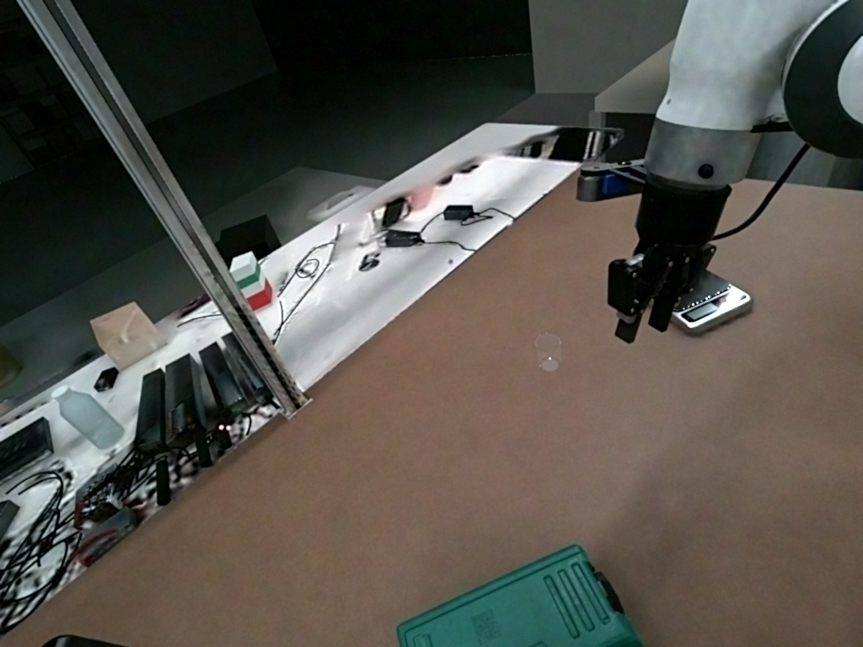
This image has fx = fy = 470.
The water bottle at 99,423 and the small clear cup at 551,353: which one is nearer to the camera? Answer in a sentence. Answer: The small clear cup is nearer.
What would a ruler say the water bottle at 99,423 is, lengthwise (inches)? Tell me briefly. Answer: Roughly 6.4 inches at its longest.
